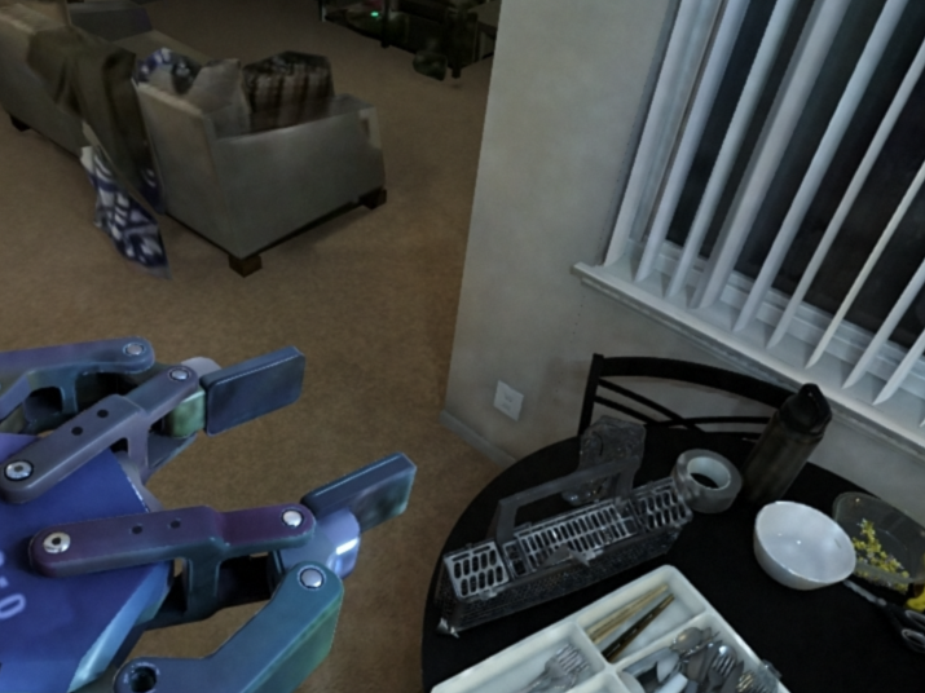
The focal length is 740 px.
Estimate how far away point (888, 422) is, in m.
1.43
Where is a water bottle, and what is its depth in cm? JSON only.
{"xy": [774, 446], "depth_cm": 135.3}
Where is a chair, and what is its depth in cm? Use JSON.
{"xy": [686, 371], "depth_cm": 159.2}
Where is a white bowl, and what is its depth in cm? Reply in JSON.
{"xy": [779, 550], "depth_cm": 137.1}
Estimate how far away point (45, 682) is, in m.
0.15
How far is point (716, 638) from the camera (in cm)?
123.8
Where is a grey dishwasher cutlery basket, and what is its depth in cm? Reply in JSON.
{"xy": [611, 561], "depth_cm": 128.1}
